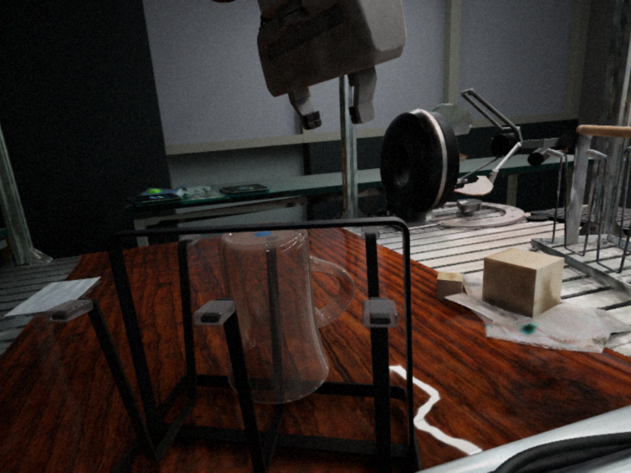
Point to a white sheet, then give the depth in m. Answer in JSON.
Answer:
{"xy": [64, 293], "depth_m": 0.578}

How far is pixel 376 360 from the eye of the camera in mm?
186

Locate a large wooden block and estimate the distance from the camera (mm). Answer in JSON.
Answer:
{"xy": [536, 286], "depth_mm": 435}

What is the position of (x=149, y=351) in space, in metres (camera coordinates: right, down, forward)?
(-0.190, 0.130, 0.403)

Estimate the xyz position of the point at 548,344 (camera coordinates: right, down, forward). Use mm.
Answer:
(227, 107, 391)

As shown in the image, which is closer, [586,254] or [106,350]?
[106,350]

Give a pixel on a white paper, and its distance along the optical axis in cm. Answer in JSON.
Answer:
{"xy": [591, 324], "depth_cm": 40.9}

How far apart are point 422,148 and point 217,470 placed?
2.364ft

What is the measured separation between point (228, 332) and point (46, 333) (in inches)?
16.22

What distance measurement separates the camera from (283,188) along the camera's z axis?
5.649 ft

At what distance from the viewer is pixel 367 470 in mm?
251

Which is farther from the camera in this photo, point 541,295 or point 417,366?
point 541,295

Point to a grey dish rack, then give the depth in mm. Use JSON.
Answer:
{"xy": [576, 210], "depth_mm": 681}

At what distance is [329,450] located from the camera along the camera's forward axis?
0.256 m

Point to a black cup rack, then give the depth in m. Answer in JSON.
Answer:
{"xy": [385, 314], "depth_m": 0.149}

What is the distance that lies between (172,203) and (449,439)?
4.794ft

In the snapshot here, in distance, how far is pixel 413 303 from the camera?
1.637 ft

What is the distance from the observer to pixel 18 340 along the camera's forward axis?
1.432 ft

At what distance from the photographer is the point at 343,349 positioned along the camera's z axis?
15.61 inches

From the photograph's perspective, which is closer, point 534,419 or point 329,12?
point 534,419

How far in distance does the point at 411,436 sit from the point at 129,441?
0.694 feet

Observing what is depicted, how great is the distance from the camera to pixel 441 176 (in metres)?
0.815
